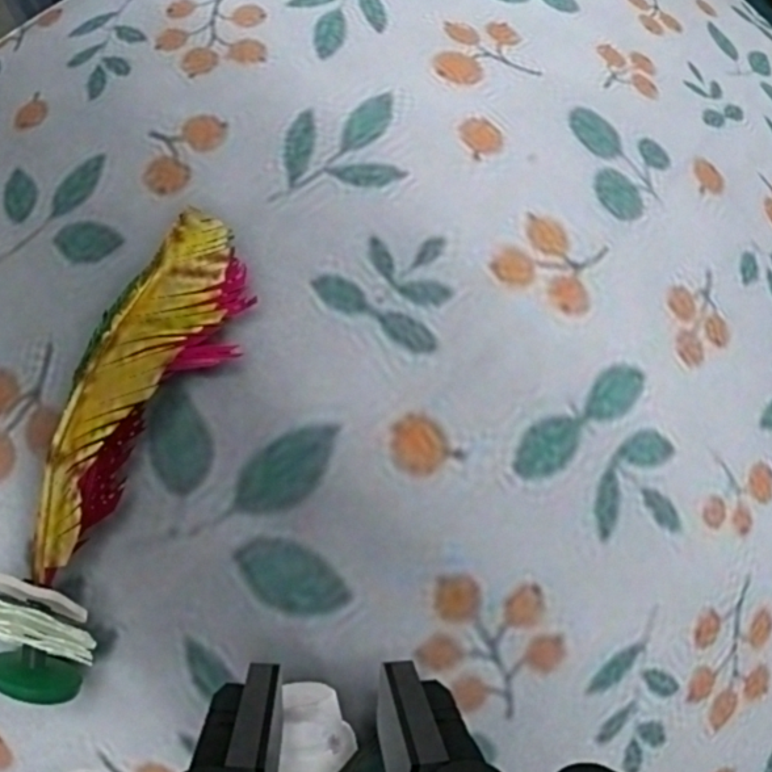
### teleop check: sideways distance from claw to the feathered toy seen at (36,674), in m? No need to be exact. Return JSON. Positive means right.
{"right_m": -0.10}

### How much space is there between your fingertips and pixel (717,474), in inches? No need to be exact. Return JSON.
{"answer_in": 8}

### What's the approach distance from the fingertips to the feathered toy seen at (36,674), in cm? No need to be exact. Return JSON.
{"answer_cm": 5}

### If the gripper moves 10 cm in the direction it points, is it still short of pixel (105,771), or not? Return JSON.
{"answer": false}

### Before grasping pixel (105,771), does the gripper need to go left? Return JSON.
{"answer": true}

